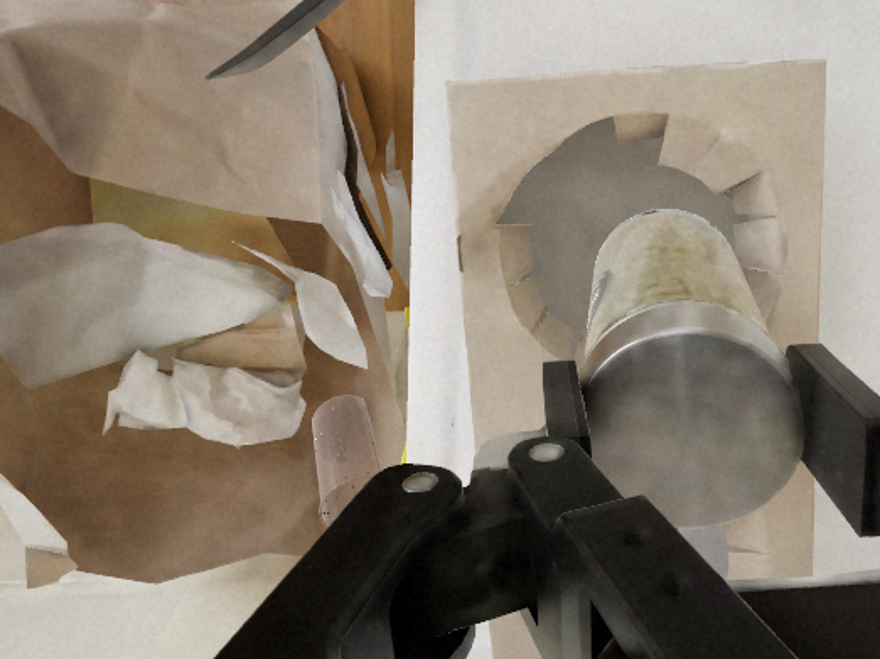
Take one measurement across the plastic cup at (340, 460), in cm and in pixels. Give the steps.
True size ~ 4.1 cm
Edge pixels: (317, 462), (377, 457)
Size in the image = sqrt((377 - 317)**2 + (462 - 457)**2) = 60 px
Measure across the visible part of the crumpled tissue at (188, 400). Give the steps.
True size ~ 12.5 cm
Edge pixels: (107, 391), (303, 413)
Size in the image = sqrt((303 - 107)**2 + (413 - 391)**2) = 197 px
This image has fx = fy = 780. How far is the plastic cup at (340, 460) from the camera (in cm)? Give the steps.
Distance = focal length * true size / size in the image = 780 * 4.1 / 60 = 53.3 cm
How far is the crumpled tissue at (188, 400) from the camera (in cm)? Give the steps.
Distance = focal length * true size / size in the image = 780 * 12.5 / 197 = 49.5 cm
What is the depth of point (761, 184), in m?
0.225
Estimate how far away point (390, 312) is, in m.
1.283
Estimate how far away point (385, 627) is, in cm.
9.1
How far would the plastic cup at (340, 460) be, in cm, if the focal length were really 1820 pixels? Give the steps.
Distance = focal length * true size / size in the image = 1820 * 4.1 / 60 = 124.4 cm
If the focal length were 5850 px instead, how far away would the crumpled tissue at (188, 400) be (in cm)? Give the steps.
Distance = focal length * true size / size in the image = 5850 * 12.5 / 197 = 371.2 cm
